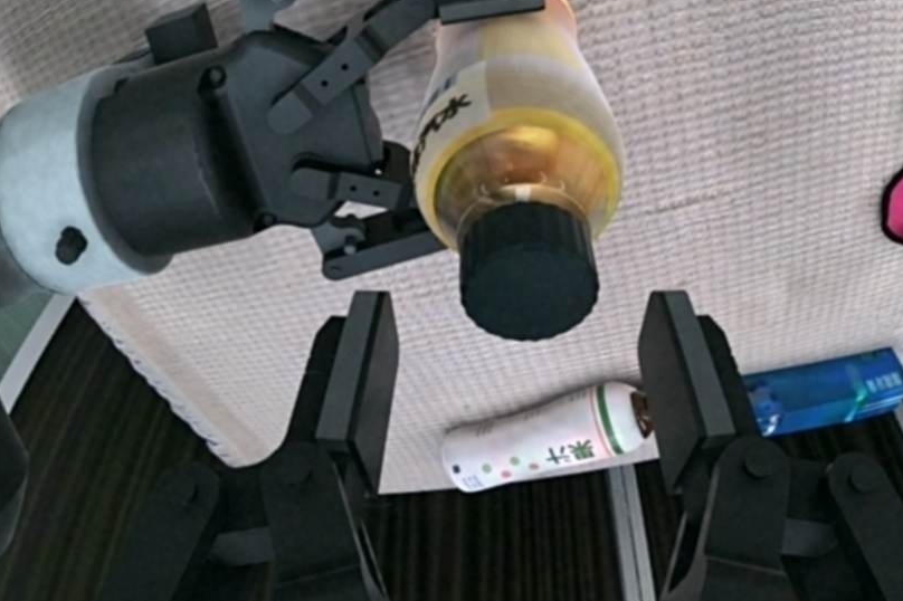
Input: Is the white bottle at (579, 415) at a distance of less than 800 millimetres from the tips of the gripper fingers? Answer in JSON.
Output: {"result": true}
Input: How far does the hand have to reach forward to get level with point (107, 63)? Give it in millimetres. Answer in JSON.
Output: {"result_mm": 214}
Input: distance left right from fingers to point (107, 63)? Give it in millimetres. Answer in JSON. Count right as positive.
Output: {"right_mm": -255}
